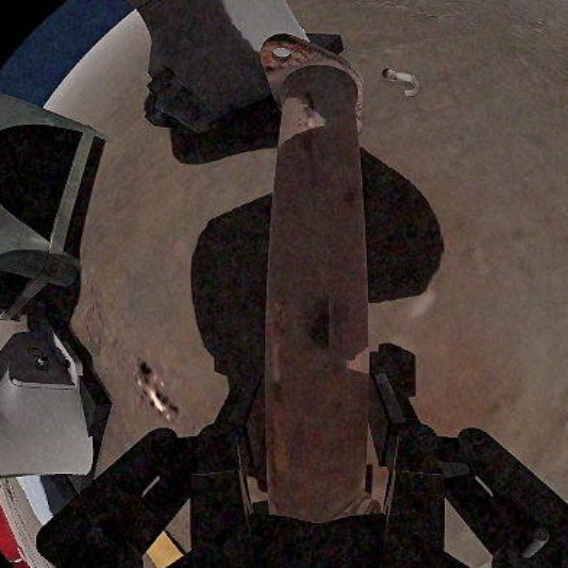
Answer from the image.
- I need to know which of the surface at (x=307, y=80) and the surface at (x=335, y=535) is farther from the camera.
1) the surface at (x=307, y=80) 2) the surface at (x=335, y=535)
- 1
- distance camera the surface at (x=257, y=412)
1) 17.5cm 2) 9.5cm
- 2
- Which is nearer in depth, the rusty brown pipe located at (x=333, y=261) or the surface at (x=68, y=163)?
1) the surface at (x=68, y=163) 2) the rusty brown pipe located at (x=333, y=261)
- 2
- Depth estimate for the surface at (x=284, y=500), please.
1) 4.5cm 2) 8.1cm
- 2
